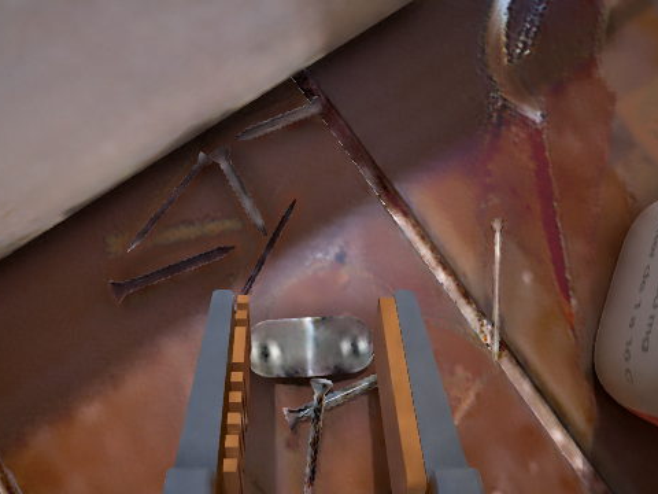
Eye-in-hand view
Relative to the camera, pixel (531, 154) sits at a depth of 177 millimetres.
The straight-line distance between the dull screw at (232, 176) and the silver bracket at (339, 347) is 56 millimetres.
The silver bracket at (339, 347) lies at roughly 159 millimetres from the camera.
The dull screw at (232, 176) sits 167 millimetres from the camera.
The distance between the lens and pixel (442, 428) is 97 millimetres.
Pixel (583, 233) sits 175 millimetres from the camera.
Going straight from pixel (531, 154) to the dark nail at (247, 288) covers 90 millimetres.
